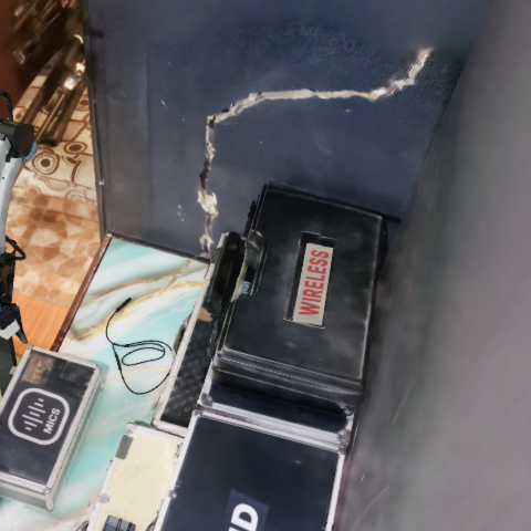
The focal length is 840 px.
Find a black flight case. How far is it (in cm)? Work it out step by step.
Location: (306, 422)
Opposite edges: (202, 386), (350, 436)
Apparent span = sqrt((350 - 202)^2 + (436 - 386)^2) = 156 px
Actual span: about 25.5 cm
Distance from the camera = focal length * actual span / apparent span = 840 * 25.5 / 156 = 137.3 cm
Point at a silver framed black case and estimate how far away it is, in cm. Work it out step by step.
Location: (41, 465)
Opposite edges: (7, 498), (65, 355)
Apparent span = sqrt((65 - 7)^2 + (498 - 355)^2) = 154 px
Actual span: about 27.7 cm
Distance from the camera = focal length * actual span / apparent span = 840 * 27.7 / 154 = 151.1 cm
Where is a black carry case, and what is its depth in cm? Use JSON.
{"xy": [322, 315], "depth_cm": 141.1}
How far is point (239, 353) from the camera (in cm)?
135.3
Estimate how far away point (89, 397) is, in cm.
154.6
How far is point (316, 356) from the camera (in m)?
1.359
